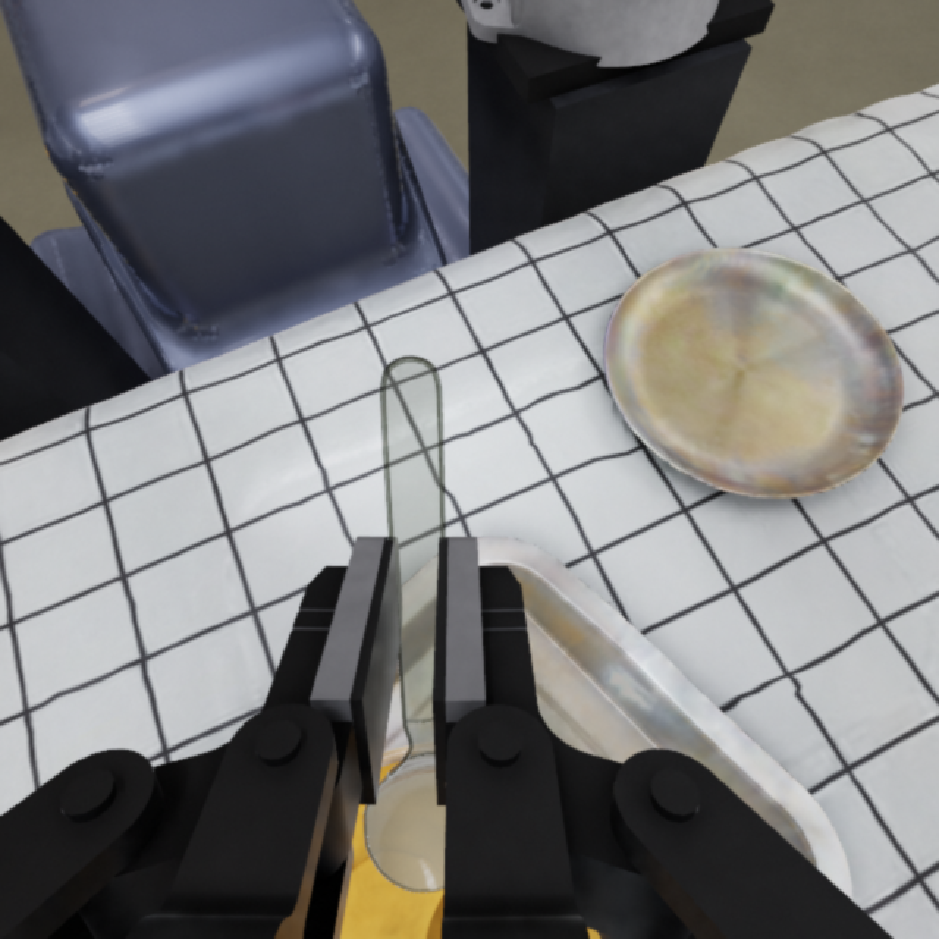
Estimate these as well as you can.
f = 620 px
Prompt: The round metal dish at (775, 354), relative to the gripper: left side or right side?
Response: right

Prompt: Distance the end effector must still advance to draw level with the round metal dish?
Response: 0.207 meters

